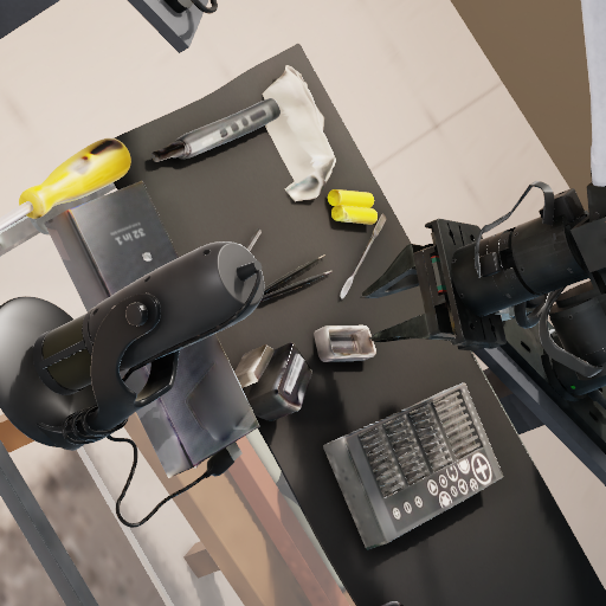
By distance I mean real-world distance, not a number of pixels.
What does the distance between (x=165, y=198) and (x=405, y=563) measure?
359mm

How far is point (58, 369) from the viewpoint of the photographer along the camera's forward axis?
1.318 meters

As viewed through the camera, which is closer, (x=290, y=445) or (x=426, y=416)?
(x=290, y=445)

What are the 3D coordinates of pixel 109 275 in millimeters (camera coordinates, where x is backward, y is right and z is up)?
(-1402, -140, 20)

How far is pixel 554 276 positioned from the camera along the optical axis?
4.814 ft

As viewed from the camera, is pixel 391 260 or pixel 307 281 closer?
pixel 307 281

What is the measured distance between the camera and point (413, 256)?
1.526 metres

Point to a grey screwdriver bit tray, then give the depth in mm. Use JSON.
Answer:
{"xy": [444, 465], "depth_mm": 1648}

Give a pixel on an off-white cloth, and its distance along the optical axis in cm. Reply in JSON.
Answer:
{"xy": [301, 136], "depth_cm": 167.8}

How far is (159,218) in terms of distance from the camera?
1.466 metres

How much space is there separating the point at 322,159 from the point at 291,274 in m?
0.129

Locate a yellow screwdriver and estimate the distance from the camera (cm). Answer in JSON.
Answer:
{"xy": [65, 179], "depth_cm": 140.3}

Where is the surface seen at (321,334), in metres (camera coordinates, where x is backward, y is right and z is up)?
(-1.599, 0.015, -0.026)

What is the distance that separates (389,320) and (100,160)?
1.217 feet

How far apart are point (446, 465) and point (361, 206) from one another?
0.242 m

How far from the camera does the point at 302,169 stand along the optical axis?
1.675 m

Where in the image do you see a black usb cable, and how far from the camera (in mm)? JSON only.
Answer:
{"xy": [225, 462], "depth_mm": 1454}

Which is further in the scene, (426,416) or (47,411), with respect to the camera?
(426,416)

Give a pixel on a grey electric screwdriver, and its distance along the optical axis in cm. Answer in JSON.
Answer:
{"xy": [204, 140], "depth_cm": 155.6}

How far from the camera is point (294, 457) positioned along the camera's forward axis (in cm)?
153.0

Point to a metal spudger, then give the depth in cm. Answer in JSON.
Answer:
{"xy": [355, 270], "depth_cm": 167.8}

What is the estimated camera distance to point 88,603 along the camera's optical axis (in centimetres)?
189.4

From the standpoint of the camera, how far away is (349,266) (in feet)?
5.516
